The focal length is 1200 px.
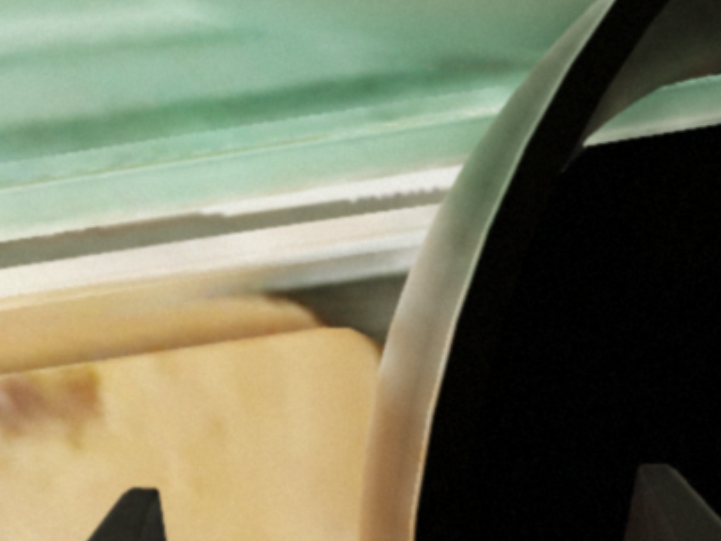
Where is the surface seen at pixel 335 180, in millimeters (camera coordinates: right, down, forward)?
(-4, -14, 189)

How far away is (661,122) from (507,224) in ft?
0.326

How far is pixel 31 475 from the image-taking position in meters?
0.214

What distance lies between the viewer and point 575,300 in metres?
0.207

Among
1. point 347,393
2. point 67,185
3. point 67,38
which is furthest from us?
point 347,393

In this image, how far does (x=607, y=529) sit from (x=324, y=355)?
2.37 inches

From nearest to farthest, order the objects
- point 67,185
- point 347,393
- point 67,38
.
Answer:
point 67,185, point 67,38, point 347,393

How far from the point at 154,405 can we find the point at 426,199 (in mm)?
70

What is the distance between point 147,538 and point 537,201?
49 mm

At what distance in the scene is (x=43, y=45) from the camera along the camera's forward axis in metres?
0.202

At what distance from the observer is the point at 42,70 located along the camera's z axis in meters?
0.201

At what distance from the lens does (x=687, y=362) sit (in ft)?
0.693

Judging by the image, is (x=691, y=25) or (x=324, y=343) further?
(x=324, y=343)

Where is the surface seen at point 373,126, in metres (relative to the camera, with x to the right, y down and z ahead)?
(0.002, -0.025, 0.204)

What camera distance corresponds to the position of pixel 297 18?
0.693ft

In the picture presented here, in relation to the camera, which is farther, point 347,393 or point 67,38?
point 347,393

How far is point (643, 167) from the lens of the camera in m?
0.210

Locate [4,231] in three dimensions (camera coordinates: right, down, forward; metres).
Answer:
(-0.053, -0.006, 0.178)

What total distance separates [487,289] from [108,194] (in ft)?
0.288

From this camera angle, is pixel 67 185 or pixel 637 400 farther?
pixel 637 400

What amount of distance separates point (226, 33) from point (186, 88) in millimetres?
13

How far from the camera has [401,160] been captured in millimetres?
192

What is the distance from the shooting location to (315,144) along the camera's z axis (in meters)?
0.191
